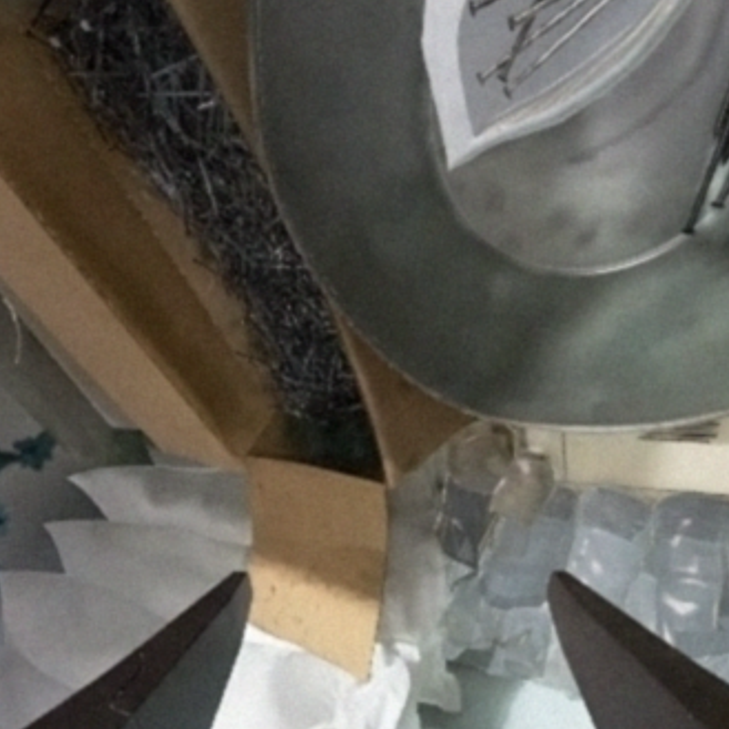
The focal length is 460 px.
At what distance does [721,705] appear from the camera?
6.5cm

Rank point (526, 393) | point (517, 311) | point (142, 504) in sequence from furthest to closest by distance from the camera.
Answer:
1. point (142, 504)
2. point (517, 311)
3. point (526, 393)

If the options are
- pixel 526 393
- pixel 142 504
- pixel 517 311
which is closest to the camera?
pixel 526 393

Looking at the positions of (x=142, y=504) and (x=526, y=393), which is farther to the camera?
(x=142, y=504)

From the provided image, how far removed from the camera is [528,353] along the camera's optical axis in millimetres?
263

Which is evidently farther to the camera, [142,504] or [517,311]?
[142,504]

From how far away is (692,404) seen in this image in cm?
19.5

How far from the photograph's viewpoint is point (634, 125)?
0.793ft

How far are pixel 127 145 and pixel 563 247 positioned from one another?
438 mm

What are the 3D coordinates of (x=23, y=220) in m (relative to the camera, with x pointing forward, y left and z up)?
(0.486, 0.319, 0.114)

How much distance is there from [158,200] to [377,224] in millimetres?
358

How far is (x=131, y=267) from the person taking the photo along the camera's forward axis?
1.731 ft

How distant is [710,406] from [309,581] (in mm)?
430

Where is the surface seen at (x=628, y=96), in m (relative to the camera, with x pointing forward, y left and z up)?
(0.239, -0.122, 0.113)

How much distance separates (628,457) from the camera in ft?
1.873

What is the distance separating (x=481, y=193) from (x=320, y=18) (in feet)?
0.383

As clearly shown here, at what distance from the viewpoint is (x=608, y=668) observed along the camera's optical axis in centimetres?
8.6

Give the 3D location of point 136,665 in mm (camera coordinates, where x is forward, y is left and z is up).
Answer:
(80, 45, -61)

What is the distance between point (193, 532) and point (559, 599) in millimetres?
706

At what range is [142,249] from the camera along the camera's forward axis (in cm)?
54.0

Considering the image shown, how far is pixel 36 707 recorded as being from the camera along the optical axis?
0.519 metres

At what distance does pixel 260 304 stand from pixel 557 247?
37.5 cm
